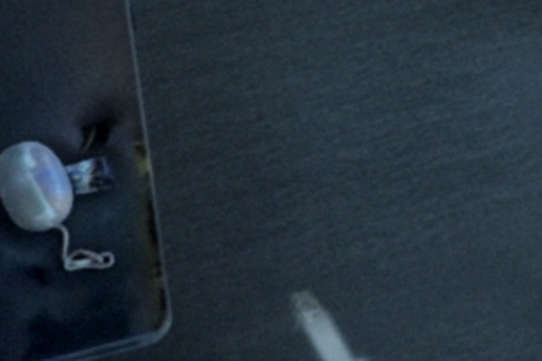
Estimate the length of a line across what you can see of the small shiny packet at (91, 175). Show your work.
Real size ≈ 3.6 cm
Opposite edges: (71, 181), (113, 170)
Size in pixels = √((113 − 71)² + (181 − 170)²) = 43 px
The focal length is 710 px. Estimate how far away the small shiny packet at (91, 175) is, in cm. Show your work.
Distance = focal length × real size ÷ size in pixels = 710 × 3.6 ÷ 43 = 59.4 cm
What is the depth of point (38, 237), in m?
0.592
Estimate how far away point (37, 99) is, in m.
0.667
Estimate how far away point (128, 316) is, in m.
0.560
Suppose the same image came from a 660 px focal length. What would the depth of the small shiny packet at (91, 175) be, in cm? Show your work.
Distance = focal length × real size ÷ size in pixels = 660 × 3.6 ÷ 43 = 55.3 cm
